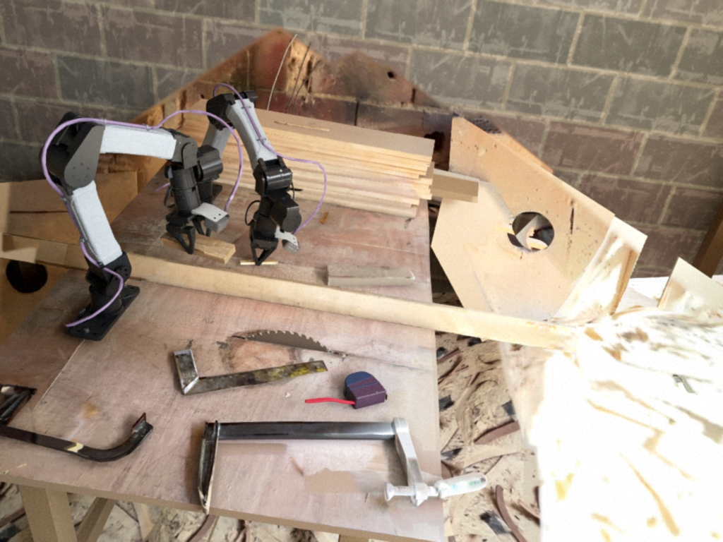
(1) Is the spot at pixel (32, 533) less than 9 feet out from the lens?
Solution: yes
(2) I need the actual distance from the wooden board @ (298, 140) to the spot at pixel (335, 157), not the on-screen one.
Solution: 0.4 feet
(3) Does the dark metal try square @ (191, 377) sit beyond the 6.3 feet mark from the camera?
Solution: no
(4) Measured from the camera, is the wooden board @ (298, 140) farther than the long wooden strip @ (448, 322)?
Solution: yes
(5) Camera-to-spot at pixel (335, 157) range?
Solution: 6.4 feet
